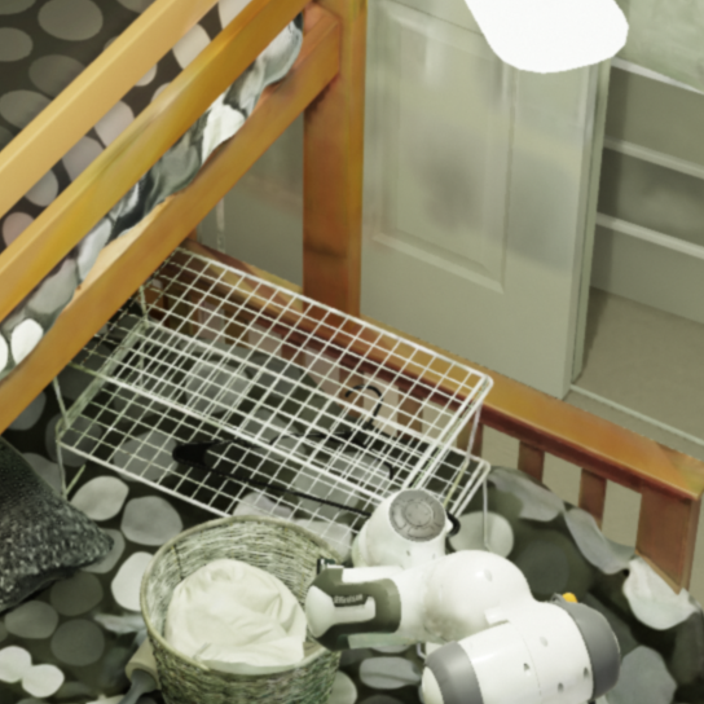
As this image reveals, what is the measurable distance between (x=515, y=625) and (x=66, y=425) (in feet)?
3.845

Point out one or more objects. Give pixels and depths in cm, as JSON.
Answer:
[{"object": "white wire shelf rack", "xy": [60, 463], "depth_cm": 457.1}, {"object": "white cloth", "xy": [209, 629], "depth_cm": 423.7}]

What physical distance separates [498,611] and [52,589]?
1144 millimetres

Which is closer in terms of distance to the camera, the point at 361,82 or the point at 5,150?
the point at 5,150

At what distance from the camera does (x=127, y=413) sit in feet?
15.602

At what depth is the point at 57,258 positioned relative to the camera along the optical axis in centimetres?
381.9

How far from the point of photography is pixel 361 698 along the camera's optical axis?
173.43 inches

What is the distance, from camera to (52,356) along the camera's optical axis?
3910mm

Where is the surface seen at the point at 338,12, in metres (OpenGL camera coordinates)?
(-0.018, 0.445, -4.268)

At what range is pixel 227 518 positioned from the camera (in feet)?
14.042

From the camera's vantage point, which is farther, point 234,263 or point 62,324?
point 234,263

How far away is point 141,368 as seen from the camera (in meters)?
4.707

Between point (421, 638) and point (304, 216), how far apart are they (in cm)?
103.6

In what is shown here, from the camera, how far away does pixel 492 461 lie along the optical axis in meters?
5.762

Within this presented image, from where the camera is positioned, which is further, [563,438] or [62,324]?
[563,438]

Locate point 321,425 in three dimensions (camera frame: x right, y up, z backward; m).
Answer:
(-0.044, -0.107, -4.762)

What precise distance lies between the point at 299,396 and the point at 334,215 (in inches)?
14.05

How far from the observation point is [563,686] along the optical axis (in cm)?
347.5
